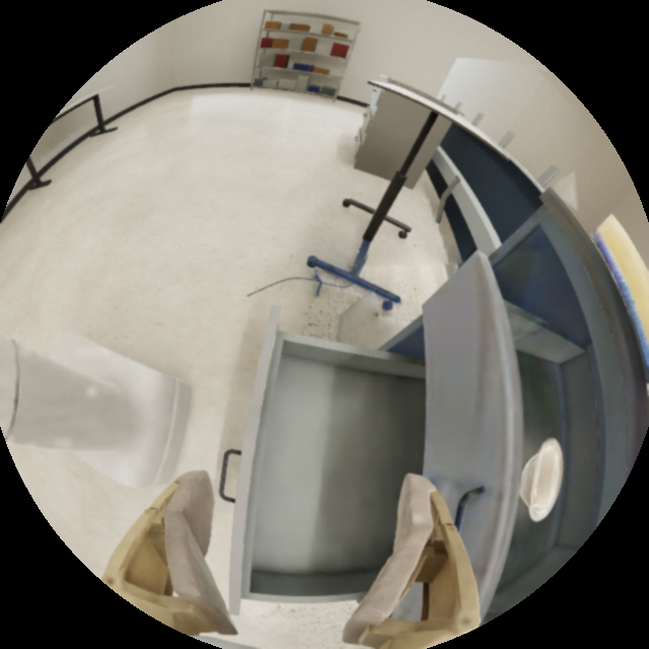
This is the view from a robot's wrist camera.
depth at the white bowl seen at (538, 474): 24.1 cm.
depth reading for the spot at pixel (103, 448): 28.7 cm.
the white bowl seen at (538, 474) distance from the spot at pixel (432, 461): 29.7 cm.
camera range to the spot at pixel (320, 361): 50.1 cm.
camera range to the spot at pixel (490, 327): 19.8 cm.
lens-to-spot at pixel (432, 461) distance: 22.9 cm.
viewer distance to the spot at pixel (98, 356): 45.0 cm.
